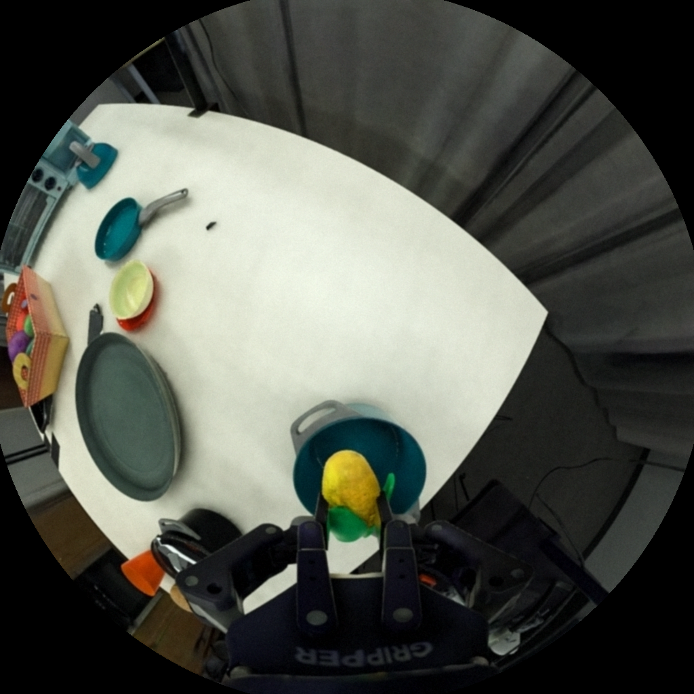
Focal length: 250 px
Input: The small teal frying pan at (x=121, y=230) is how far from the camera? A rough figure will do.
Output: Approximately 0.27 m.
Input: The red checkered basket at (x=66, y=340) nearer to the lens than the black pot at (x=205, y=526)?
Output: No.
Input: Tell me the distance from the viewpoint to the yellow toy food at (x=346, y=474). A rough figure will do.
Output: About 0.12 m from the camera.
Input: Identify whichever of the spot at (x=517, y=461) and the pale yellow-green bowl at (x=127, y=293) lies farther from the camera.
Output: The spot at (x=517, y=461) is more distant.
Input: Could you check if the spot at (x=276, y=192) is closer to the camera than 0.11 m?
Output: No.
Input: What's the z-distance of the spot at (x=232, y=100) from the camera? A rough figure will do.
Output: 0.80 m, roughly.
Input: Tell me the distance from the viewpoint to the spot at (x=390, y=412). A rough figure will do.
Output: Looks like 0.27 m.
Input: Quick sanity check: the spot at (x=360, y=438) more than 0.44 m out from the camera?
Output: No.
